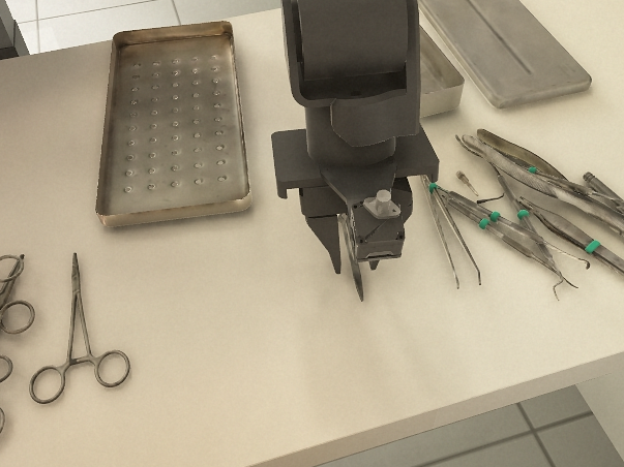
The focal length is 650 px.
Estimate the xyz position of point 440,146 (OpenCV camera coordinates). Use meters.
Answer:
(0.114, -0.078, 0.580)

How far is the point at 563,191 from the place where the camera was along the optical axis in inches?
20.47

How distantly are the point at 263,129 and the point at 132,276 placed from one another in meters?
0.189

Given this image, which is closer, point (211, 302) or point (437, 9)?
point (211, 302)

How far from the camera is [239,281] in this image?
490 mm

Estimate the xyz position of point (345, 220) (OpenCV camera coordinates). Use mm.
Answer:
(26, -10, 522)

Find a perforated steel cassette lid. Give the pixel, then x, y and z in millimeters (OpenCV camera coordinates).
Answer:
(233, 190), at (-66, -36, 549)

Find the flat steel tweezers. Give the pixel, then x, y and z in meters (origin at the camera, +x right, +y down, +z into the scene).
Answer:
(590,245), at (0.210, 0.009, 0.494)

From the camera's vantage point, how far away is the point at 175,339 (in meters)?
0.459

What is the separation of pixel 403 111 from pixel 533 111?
0.277 meters

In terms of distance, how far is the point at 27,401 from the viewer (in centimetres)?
43.2

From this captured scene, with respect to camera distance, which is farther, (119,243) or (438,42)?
(438,42)

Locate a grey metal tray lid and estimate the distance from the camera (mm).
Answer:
(493, 35), 668 mm

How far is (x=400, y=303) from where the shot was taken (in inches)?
18.65

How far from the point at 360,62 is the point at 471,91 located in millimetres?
298

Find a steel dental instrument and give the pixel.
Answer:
(476, 207)

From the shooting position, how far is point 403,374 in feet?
1.433

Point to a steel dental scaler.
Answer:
(525, 213)

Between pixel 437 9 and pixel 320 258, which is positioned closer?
pixel 320 258

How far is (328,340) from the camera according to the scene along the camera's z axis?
1.494ft

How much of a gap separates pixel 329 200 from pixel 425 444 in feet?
2.954

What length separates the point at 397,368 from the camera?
0.440 meters
